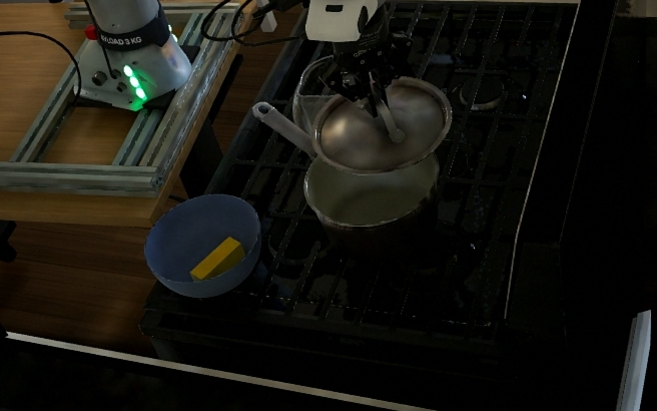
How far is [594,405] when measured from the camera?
5.150 feet

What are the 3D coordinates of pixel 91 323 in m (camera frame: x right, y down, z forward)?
(-0.635, 0.315, 2.787)

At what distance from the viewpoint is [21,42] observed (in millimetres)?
2167

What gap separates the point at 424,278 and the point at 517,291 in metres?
0.33

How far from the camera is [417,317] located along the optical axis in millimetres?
1437

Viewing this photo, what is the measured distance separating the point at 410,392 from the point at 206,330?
12.03 inches

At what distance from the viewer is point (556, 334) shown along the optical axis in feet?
3.99

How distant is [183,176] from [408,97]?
70.9 centimetres

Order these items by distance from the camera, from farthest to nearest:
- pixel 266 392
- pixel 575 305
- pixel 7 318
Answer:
pixel 7 318 → pixel 266 392 → pixel 575 305

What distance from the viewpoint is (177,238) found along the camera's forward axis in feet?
5.06

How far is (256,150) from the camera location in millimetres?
1740

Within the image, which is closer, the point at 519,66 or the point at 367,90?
the point at 367,90

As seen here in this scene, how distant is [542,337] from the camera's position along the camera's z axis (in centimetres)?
122.8

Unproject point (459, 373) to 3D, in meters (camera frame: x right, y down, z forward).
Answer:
(0.170, 0.219, 1.346)

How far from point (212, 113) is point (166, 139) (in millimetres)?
286

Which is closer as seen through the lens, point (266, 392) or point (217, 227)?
point (266, 392)

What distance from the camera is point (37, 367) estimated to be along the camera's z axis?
4.938 ft
